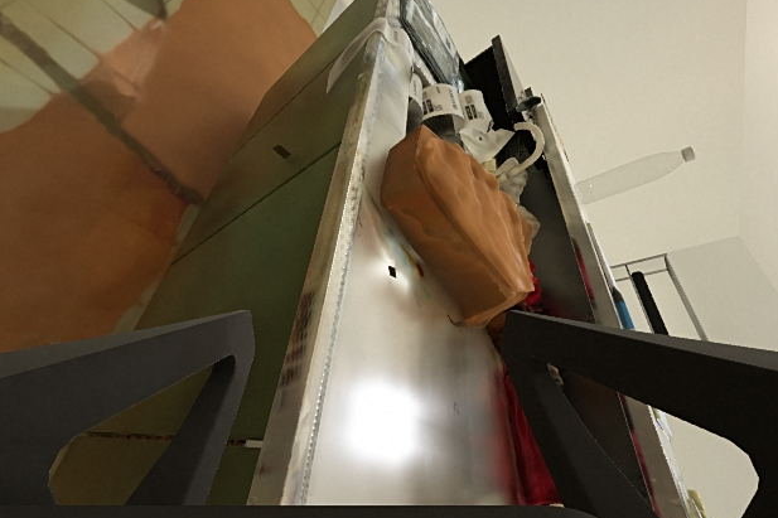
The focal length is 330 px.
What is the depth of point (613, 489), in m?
0.065
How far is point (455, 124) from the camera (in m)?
0.975
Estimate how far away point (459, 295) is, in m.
0.618
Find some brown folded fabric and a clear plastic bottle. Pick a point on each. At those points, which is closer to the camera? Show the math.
Brown folded fabric: at (444, 158), depth ≈ 55.2 cm
Clear plastic bottle: at (619, 179), depth ≈ 75.2 cm
Comparison: 55.2 < 75.2
Closer: brown folded fabric
